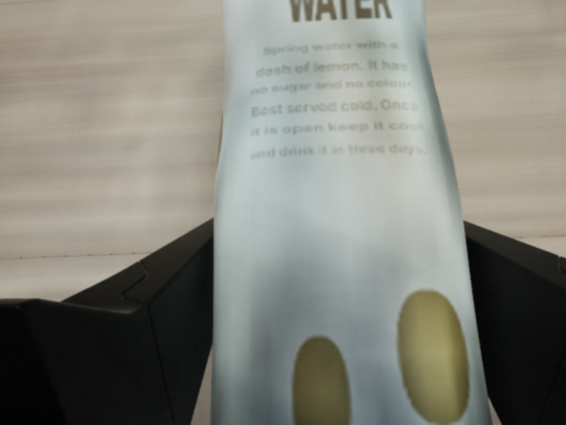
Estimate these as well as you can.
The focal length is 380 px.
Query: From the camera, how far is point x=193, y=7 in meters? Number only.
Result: 0.211
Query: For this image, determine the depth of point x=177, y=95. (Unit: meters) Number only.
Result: 0.195
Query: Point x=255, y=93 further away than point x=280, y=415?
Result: yep
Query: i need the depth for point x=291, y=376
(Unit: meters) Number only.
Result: 0.067
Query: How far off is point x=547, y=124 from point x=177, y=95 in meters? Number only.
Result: 0.180
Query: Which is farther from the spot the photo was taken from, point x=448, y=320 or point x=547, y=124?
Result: point x=547, y=124
